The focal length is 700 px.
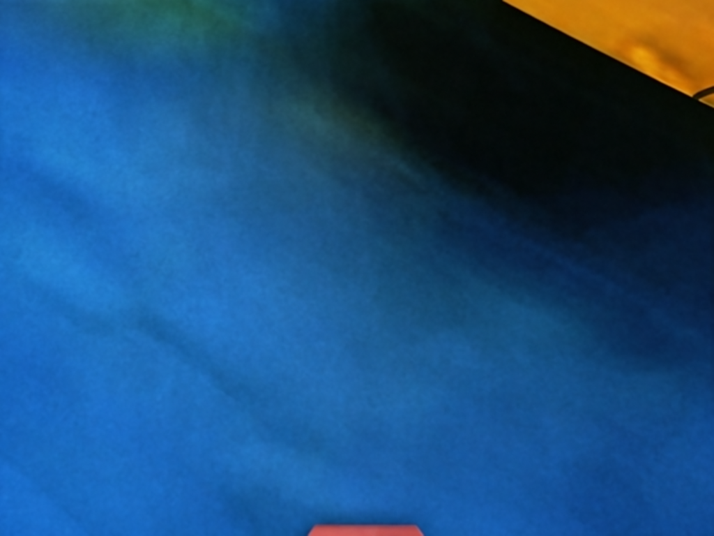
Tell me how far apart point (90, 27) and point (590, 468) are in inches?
8.55

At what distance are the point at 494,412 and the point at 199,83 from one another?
5.68 inches

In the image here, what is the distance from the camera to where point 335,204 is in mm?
224

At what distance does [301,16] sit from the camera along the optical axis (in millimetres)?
242

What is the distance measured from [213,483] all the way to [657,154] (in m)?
0.17

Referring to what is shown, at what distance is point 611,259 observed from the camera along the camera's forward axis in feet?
0.71

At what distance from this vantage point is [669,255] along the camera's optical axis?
0.22m

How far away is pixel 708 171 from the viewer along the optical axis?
0.740 feet

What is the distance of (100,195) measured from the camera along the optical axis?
225mm

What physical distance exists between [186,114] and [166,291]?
2.41 inches

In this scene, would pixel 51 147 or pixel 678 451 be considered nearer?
pixel 678 451

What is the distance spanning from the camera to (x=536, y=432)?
0.20m

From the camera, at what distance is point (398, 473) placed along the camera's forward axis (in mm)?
203

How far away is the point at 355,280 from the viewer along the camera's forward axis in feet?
0.71

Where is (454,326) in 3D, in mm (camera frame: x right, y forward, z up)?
(30, 214, -18)

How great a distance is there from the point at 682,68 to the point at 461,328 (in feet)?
0.32

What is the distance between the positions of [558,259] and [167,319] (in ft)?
0.40

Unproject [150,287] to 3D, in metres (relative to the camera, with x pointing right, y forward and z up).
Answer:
(-0.064, 0.217, -0.006)

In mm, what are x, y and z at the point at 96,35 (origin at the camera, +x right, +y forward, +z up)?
(-90, 241, 80)

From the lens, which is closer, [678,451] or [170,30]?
[678,451]
